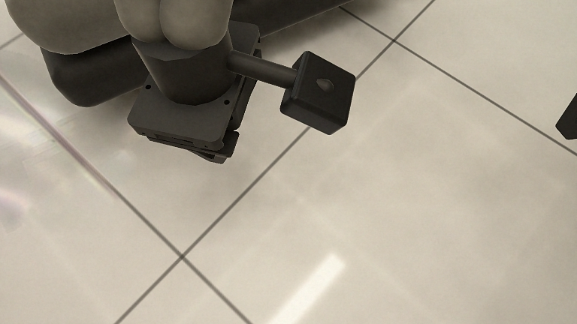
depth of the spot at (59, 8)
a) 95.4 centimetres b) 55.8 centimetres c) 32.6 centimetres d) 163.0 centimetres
c
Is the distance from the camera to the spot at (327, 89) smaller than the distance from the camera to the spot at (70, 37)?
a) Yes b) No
a
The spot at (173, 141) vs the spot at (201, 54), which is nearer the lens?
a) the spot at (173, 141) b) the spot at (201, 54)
b
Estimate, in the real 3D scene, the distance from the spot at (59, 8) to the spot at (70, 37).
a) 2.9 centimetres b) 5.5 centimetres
a
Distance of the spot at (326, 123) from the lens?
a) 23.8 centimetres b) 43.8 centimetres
a
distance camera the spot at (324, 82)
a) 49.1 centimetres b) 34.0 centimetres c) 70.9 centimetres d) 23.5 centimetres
d
